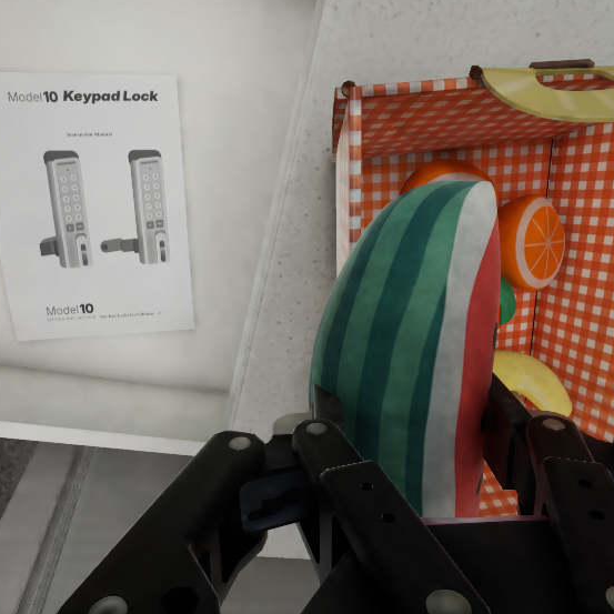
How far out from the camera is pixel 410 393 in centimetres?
13.5

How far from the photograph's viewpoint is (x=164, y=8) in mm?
396

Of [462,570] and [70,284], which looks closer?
[462,570]

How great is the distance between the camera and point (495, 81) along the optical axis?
0.634 ft

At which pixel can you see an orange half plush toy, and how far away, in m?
(537, 224), 0.290 m

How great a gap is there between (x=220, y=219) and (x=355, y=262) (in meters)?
0.323

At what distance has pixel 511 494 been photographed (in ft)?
1.121

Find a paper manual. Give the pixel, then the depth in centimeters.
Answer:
[61, 258], 43.2 centimeters

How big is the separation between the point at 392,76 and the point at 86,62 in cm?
25.2

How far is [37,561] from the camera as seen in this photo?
1.384 ft

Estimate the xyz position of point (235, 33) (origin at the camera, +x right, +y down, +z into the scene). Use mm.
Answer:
(-57, -220, 411)

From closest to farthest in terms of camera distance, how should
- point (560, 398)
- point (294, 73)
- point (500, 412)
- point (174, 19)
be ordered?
point (500, 412)
point (560, 398)
point (174, 19)
point (294, 73)

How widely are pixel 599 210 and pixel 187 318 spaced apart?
1.091 ft

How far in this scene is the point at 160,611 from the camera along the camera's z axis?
0.252 ft

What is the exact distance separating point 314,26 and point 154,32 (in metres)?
0.176

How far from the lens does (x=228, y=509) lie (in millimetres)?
119

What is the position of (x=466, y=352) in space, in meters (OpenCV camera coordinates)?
(0.042, 0.012, 0.135)

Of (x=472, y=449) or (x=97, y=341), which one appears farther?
(x=97, y=341)

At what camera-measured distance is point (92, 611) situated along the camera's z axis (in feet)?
0.249
